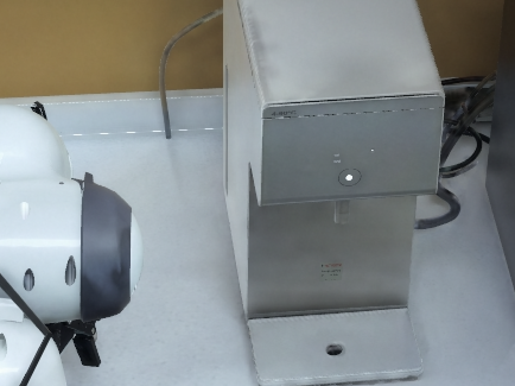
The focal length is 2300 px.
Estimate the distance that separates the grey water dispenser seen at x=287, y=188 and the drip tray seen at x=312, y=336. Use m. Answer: Roughly 0.27 m.
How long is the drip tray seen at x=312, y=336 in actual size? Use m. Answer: That's around 0.18 m.
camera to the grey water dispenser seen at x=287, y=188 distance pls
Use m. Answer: Estimated at 2.29 m.
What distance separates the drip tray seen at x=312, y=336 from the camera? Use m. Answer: 2.50 m, roughly.
